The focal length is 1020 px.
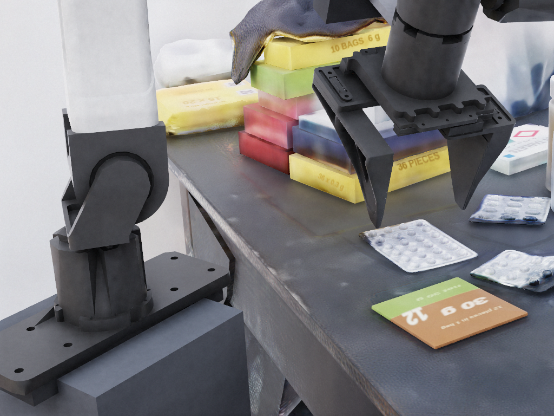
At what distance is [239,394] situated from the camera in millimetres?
752

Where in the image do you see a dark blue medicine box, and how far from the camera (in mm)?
[342, 163], 914 mm

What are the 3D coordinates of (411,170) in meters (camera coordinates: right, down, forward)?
(0.125, -0.034, 0.944)

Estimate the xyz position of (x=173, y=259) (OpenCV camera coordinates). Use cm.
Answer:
(-8.1, 4.1, 79.8)

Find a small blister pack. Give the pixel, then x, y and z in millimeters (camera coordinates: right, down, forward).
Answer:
(496, 213), at (187, 4, 866)

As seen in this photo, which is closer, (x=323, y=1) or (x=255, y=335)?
(x=323, y=1)

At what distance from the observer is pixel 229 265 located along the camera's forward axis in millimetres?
1089

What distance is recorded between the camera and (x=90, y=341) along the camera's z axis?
2.235 feet

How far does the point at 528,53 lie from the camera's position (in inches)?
43.51

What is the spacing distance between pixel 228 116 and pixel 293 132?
0.18 metres

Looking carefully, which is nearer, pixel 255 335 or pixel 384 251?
pixel 384 251

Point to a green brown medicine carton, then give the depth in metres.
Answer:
(468, 316), 0.694 metres

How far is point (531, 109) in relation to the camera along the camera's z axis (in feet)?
3.71

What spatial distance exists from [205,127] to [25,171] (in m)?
0.28

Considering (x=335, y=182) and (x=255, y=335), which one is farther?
(x=255, y=335)

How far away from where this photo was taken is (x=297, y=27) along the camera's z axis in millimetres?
968

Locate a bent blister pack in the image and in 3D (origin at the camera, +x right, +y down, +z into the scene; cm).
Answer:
[525,278], at (18.1, 5.1, 74.1)

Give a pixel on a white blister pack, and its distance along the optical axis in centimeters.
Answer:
(410, 239), 82.7 centimeters

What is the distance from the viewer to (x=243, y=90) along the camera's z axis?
1.16 meters

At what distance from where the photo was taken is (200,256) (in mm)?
1205

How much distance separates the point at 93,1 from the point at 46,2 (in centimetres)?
62.6

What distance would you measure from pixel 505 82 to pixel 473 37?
0.198 ft
